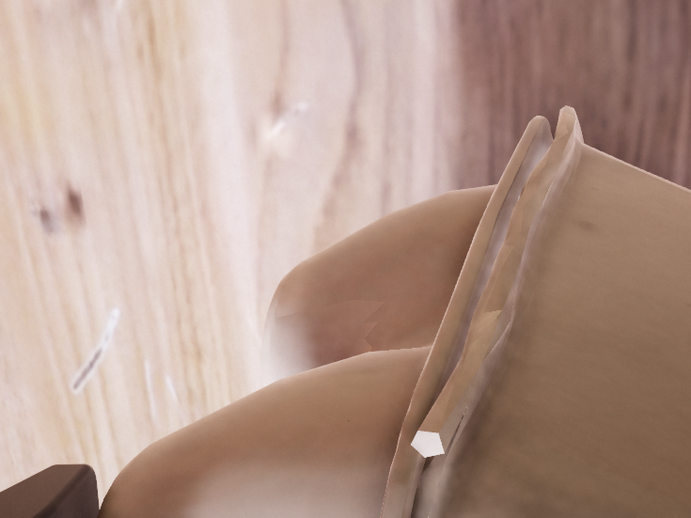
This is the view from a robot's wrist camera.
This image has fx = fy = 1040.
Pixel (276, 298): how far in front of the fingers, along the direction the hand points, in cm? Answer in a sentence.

The gripper's remaining advance to be level with pixel (276, 298) is 3.6 cm.

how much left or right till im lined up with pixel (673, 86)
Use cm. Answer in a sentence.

The horizontal offset in the image from the tool tip to pixel (673, 86) is 5.0 cm to the right.

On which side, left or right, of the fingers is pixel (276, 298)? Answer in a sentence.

For alignment with pixel (276, 298), the direction of travel is left.

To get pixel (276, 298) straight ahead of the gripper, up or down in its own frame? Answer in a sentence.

In the gripper's frame, the vertical direction toward pixel (276, 298) is up.

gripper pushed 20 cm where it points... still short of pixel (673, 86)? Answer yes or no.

no

